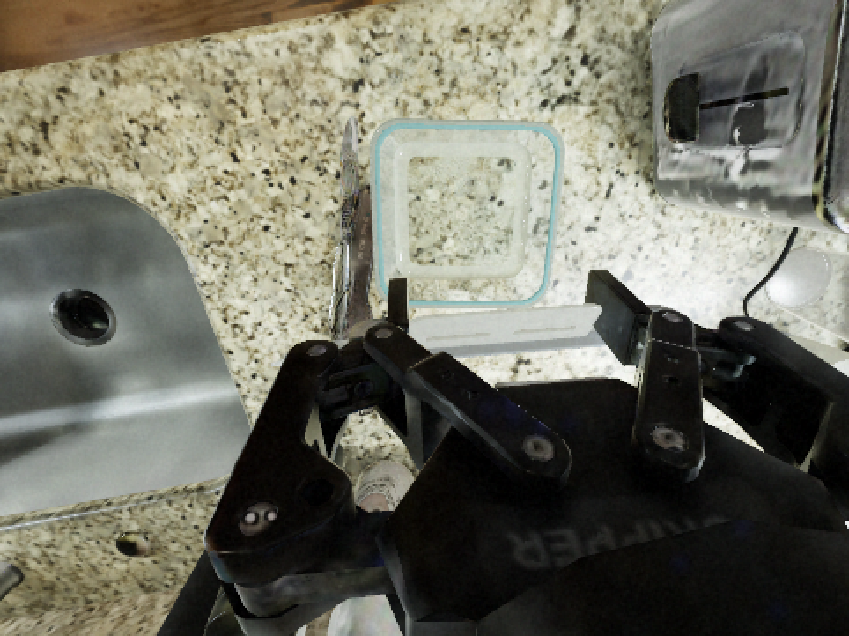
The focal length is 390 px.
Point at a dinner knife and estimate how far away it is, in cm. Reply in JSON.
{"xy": [346, 214], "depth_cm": 39.2}
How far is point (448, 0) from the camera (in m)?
0.344
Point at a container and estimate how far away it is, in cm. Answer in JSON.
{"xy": [513, 192], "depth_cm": 39.2}
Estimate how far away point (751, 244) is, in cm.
42.8
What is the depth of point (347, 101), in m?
0.364
